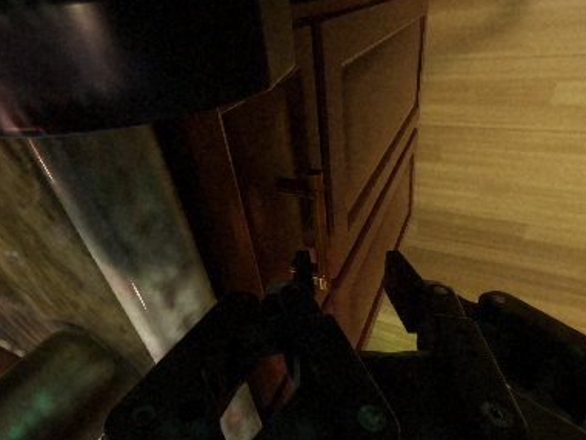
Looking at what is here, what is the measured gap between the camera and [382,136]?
488mm

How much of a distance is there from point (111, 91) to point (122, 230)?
0.174 feet

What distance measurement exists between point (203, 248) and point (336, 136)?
183 millimetres

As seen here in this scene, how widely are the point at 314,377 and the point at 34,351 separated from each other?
6.12 inches

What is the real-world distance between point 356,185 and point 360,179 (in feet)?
0.062

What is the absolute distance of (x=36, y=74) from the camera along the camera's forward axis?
0.220 feet

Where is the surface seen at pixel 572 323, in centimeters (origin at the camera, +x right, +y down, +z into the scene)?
(90.0, 33.0, 106.0)

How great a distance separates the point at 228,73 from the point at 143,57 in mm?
19

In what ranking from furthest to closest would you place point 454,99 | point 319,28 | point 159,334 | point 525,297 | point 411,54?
1. point 525,297
2. point 454,99
3. point 411,54
4. point 319,28
5. point 159,334

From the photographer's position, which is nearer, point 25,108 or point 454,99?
point 25,108

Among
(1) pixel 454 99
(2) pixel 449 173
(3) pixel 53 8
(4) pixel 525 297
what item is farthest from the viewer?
(4) pixel 525 297

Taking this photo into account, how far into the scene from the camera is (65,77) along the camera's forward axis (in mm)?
67

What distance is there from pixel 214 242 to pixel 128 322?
0.204 ft

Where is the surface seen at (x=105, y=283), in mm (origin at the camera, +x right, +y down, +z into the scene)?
(-69, 23, 123)

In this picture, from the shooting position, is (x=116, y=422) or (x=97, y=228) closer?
(x=116, y=422)

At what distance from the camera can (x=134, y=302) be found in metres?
0.125

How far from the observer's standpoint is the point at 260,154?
209mm

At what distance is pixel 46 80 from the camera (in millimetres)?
68

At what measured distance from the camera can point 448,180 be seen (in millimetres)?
976

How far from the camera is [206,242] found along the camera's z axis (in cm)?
18.6

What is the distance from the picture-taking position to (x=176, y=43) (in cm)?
6.9

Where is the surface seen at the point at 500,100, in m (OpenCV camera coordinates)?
(0.521, -0.300, 0.797)
